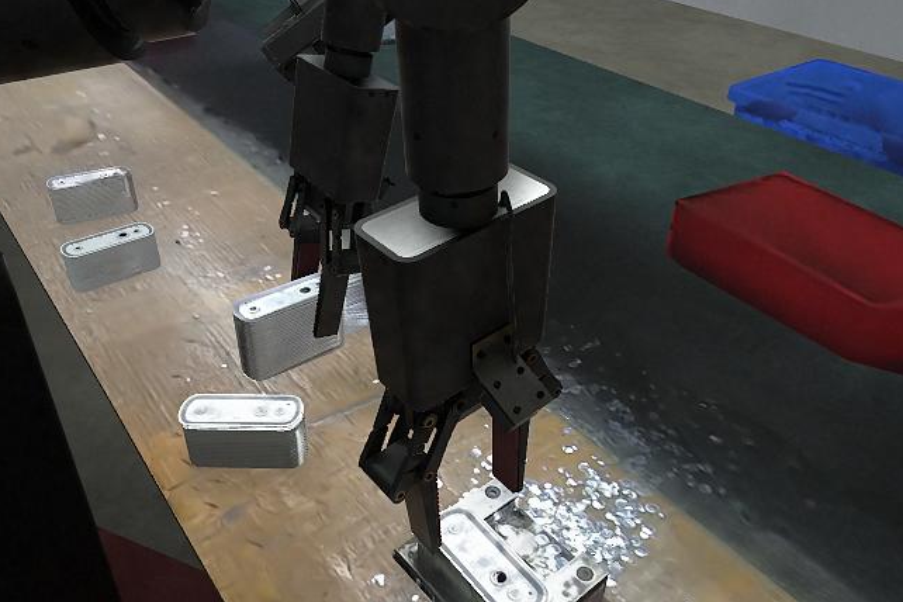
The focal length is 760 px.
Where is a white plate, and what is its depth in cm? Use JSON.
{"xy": [478, 556], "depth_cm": 51.6}
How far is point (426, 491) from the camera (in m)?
0.429
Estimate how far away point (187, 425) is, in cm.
60.5
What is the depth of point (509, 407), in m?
0.376
